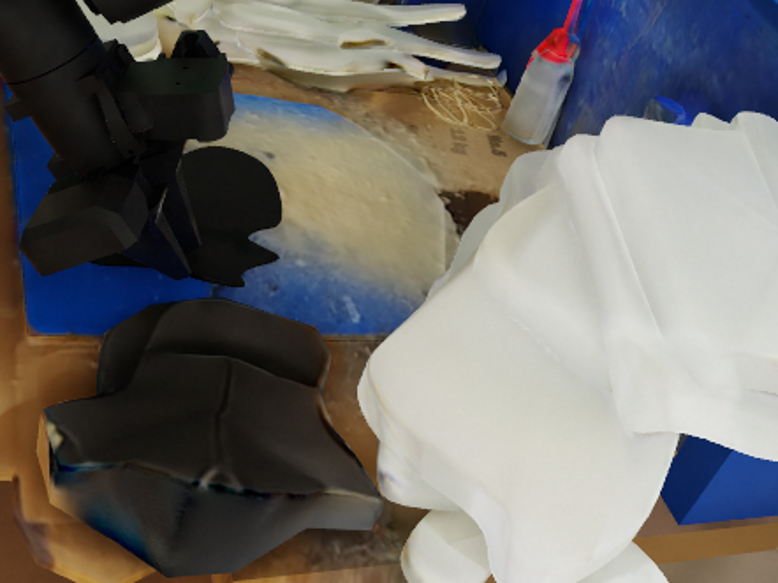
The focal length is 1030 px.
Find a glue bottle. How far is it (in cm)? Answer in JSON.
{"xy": [548, 71], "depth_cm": 97.3}
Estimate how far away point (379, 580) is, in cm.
57.8
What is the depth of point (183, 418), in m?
0.545
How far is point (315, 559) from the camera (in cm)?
55.6
